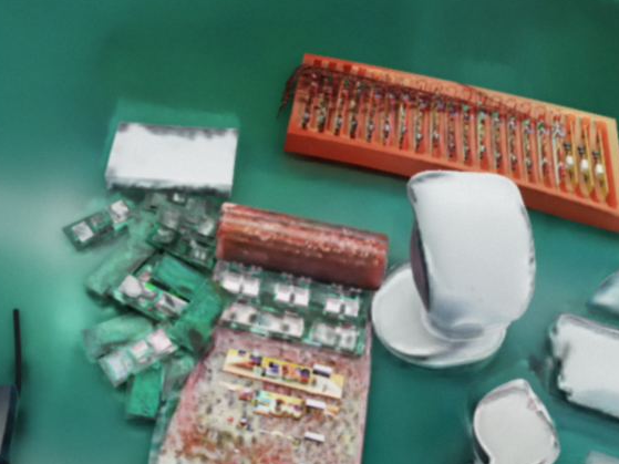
Please estimate how far the surface at (216, 98) lies from the surface at (312, 93).
About 110 mm apart.
I'm wondering how far the circuit board at (291, 378) is from the surface at (310, 178).
About 244 mm, straight-line.
From the camera's point of view, which is nearer: the surface at (83, 383) or the surface at (90, 160)?
The surface at (83, 383) is closest.
Say the depth of the surface at (310, 178).
It's 810 mm away.
Between the surface at (83, 383) and the surface at (148, 112), what's the distance?
roughly 331 mm
How much distance separates the camera from the surface at (148, 112)?
Maybe 836 mm.
In three-dimensional space, how far apart are the surface at (90, 160) and the surface at (161, 255)?
approx 148 mm
Give the depth of the circuit board at (291, 378) relative to the camera.
647 mm or so.
